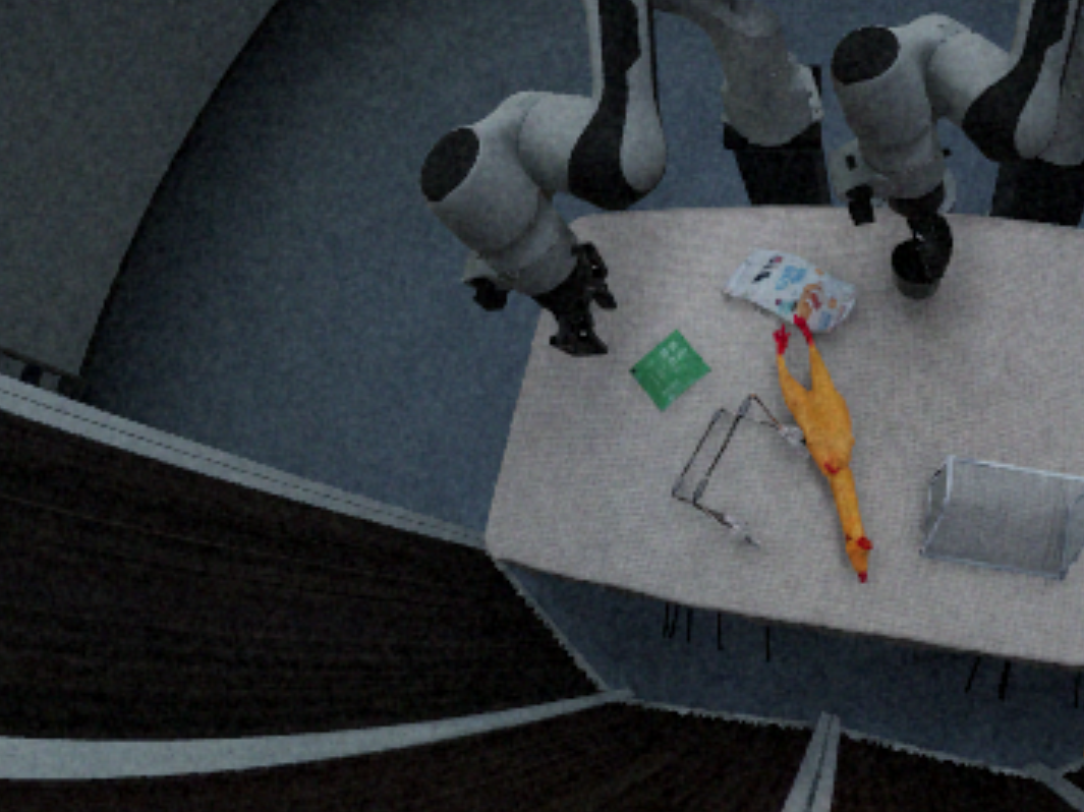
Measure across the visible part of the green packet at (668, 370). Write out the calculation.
Actual size ≈ 9.2 cm
Opposite edges: (646, 390), (692, 350)
Size in pixels = √((692 − 646)² + (390 − 350)²) = 61 px
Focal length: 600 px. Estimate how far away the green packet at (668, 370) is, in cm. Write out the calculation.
Distance = focal length × actual size ÷ size in pixels = 600 × 9.2 ÷ 61 = 90.5 cm
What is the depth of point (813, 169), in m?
0.888
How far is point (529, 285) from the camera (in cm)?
58.0
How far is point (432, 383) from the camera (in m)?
2.084
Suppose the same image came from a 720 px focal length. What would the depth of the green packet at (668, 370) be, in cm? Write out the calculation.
Distance = focal length × actual size ÷ size in pixels = 720 × 9.2 ÷ 61 = 108.6 cm
